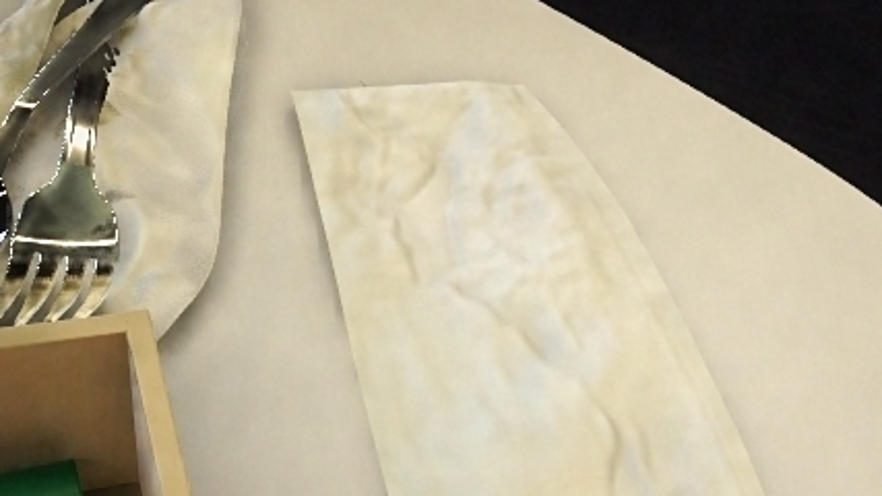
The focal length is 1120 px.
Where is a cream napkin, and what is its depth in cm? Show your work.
Pixel: (155, 203)
Edge pixels: (97, 124), (228, 143)
Apparent size = sqrt((228 - 97)^2 + (143 - 124)^2) = 132 px
True size: about 3.6 cm
Distance = focal length * true size / apparent size = 1120 * 3.6 / 132 = 30.5 cm
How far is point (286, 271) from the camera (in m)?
0.320
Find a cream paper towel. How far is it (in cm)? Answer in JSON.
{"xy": [482, 377], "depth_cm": 31.6}
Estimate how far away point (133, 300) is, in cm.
29.1
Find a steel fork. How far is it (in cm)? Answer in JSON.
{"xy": [60, 209], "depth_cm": 30.3}
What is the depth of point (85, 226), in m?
0.304
